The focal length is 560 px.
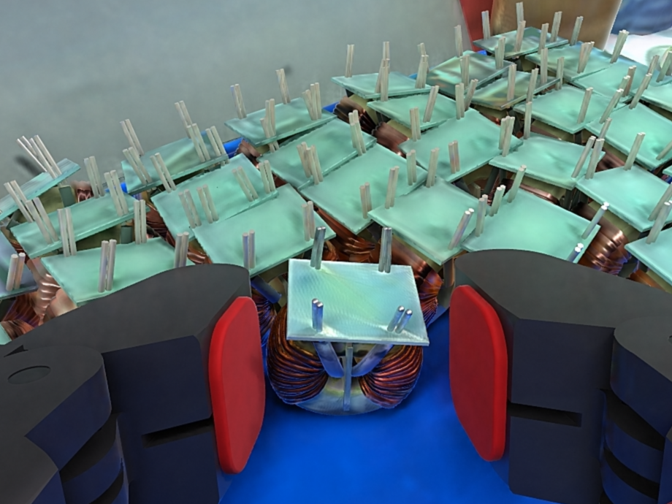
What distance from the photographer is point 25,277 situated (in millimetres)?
157

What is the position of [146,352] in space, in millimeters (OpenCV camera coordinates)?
(-34, 18, 99)

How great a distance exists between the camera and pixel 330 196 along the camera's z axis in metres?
0.178

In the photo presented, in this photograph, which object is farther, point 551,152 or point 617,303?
point 551,152

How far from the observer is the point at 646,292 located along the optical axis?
0.110 m

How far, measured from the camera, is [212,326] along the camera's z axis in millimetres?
110

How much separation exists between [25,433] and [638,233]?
0.171 m

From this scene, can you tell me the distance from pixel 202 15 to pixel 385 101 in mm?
91

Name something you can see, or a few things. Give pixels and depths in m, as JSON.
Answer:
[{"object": "copper coil", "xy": [369, 326], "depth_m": 0.137}]

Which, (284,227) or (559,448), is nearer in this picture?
(559,448)

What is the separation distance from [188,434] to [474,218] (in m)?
0.103

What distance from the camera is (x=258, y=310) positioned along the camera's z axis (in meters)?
0.166

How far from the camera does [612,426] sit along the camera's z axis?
0.090 metres

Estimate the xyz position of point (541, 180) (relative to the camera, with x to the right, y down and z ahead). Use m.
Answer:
(0.066, -0.023, 0.178)

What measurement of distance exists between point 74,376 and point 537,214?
5.16 inches

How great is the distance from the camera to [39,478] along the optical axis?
2.47 inches

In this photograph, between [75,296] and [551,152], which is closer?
[75,296]

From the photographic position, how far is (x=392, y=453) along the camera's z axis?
0.512 feet
